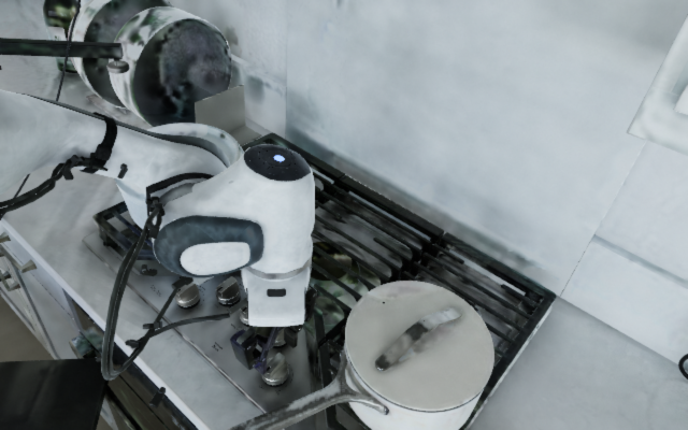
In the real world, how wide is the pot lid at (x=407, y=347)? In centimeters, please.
~20.0 cm
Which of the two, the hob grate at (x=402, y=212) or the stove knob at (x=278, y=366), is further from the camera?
the hob grate
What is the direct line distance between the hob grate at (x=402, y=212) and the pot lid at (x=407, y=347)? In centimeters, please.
~46.9 cm
